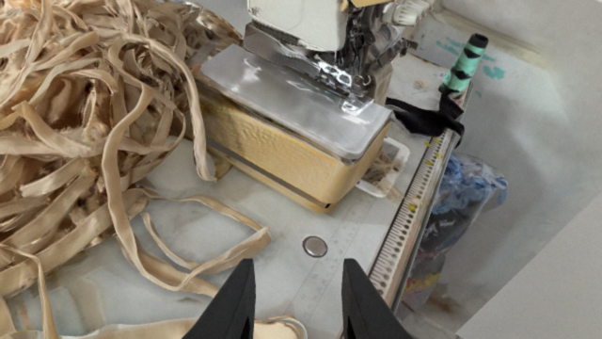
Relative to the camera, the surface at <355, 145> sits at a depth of 37.8 centimetres.
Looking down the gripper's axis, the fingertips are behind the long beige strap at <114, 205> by 17.4 centimetres.
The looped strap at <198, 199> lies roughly 29.4 centimetres from the fingertips.
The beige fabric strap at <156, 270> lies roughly 24.7 centimetres from the fingertips.
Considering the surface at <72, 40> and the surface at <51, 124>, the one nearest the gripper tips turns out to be the surface at <51, 124>.
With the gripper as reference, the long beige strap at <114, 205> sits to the left.
